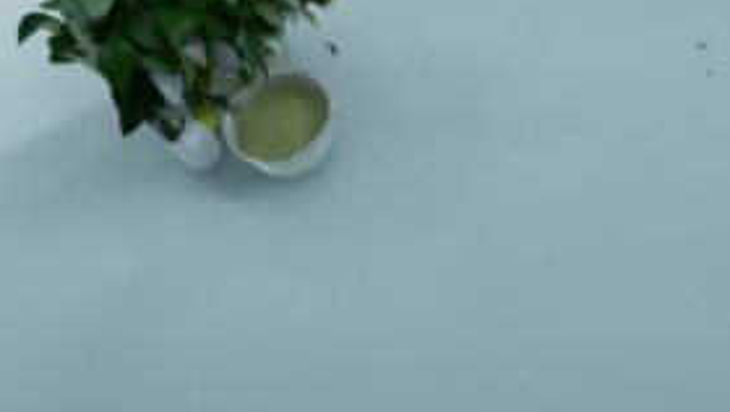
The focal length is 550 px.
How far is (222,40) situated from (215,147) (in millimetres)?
245

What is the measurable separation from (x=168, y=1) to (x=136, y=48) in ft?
0.234

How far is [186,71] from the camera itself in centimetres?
63.0

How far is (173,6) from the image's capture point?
61.6 cm

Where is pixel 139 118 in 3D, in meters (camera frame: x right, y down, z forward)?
(-0.331, -0.136, 0.736)

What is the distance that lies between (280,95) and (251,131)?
0.072m

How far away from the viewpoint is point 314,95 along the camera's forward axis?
80.7 cm

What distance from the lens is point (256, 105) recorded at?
82.0cm

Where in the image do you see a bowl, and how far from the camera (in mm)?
(288, 79), 821 mm

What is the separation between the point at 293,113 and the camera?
2.621ft

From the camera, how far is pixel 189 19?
0.600 m

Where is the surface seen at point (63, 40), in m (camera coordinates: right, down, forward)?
(-0.367, -0.210, 0.578)

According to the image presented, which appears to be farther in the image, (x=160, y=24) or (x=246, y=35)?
(x=246, y=35)

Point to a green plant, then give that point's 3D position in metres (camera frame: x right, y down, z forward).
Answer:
[152,45], at (-0.256, -0.201, 0.600)

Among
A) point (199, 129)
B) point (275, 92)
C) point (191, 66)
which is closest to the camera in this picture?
point (191, 66)

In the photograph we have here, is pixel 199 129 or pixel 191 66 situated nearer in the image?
pixel 191 66

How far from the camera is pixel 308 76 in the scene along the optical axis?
0.799 meters

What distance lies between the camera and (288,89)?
82.0cm
